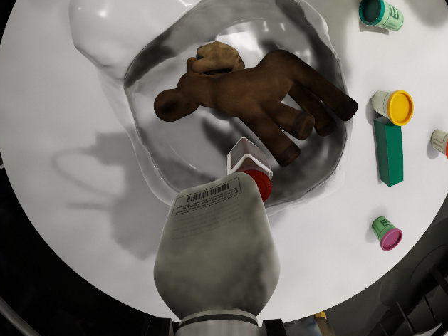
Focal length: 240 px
Which is closer to the manipulator's fingertips, the yellow lid play dough container seen at [380, 102] or the brown plush toy seen at [266, 116]? -> The fingertips lie closer to one of the yellow lid play dough container seen at [380, 102] and the brown plush toy seen at [266, 116]: the brown plush toy.
which one closer to gripper, the bottle seen at [209, 268] or the green block seen at [393, 149]? -> In the comparison of the bottle seen at [209, 268] and the green block seen at [393, 149], the gripper's nearest is the bottle.
How far is the pink lid play dough container seen at [385, 226] from the end of the gripper fingers? -> The straight-line distance between the gripper tips and the pink lid play dough container seen at [385, 226] is 41.5 centimeters.
